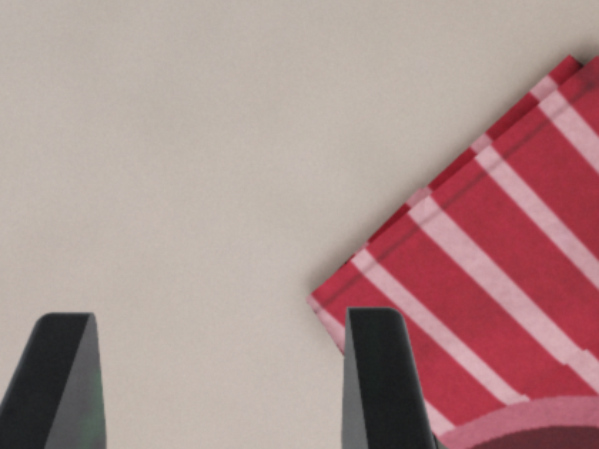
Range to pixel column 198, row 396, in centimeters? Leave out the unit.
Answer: 35.9
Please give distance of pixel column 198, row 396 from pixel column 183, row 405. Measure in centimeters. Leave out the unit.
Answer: 0.7
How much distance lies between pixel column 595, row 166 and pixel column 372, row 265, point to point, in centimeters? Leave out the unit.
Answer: 7.9
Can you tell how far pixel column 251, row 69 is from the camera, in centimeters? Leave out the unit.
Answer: 30.6
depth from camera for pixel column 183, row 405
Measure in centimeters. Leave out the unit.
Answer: 36.1
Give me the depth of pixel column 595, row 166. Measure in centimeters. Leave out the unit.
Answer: 31.1
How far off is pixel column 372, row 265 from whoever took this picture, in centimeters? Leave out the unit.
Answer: 32.6
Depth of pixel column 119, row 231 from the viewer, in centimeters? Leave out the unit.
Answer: 33.0
